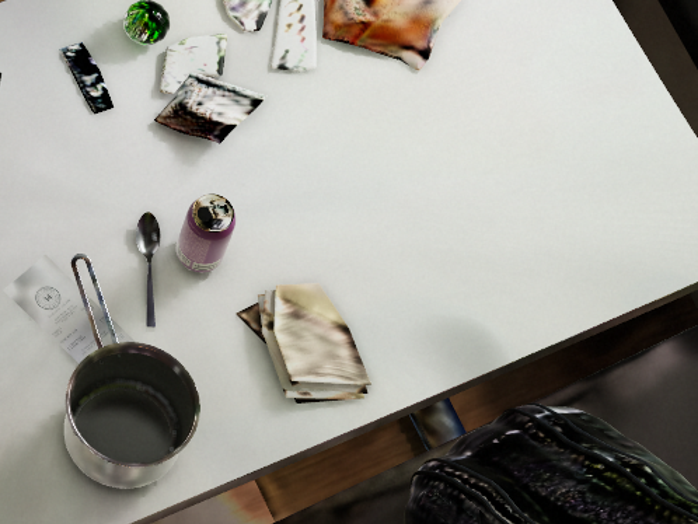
To grasp the purple soda can at 219,219, what opening width is needed? Answer: roughly 0.07 meters
What distance separates the white sachet at 297,51 from the camera? Answer: The depth is 4.33 meters.
Range to the purple soda can at 219,219? Answer: Around 4.07 meters.
